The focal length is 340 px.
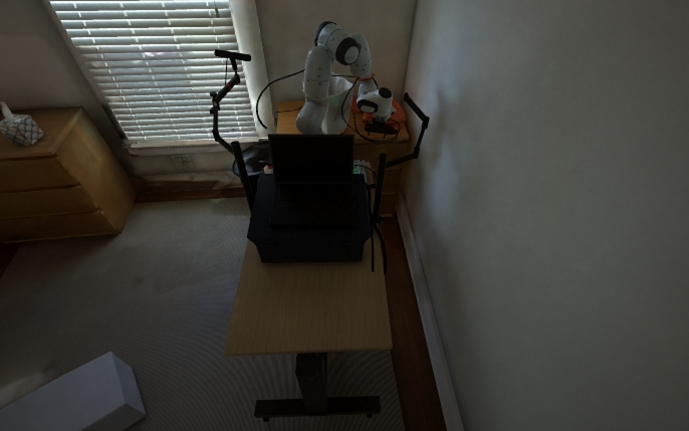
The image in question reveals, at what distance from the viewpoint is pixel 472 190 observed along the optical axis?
135.6cm

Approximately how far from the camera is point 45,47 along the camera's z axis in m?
1.975

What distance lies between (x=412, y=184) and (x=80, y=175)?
2.105 meters

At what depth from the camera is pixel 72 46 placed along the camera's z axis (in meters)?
1.941

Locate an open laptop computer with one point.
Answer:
(327,201)

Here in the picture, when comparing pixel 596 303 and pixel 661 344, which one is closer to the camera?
pixel 661 344

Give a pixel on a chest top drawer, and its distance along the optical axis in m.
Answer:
(57, 171), 2.032 m

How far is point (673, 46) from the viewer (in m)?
0.560

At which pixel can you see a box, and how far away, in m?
(90, 407), 1.538 m

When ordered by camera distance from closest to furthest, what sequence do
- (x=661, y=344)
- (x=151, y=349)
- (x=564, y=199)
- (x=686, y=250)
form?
(x=686, y=250)
(x=661, y=344)
(x=564, y=199)
(x=151, y=349)

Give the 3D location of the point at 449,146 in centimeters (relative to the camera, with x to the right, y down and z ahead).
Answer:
(49.8, -32.6, 158.9)

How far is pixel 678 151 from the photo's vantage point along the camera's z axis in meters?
0.556

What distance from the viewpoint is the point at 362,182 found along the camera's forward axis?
1.575m

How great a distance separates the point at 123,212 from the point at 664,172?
2970mm

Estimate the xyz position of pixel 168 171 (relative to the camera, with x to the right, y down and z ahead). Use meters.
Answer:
(-1.377, -0.344, 2.694)

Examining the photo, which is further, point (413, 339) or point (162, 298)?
point (162, 298)

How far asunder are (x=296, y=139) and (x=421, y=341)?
1.384m

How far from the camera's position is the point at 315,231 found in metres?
1.370

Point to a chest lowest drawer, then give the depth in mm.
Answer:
(97, 221), 2370 mm

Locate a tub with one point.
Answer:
(281, 250)

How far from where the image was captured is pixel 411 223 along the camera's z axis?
93.00 inches

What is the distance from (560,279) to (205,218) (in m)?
2.407
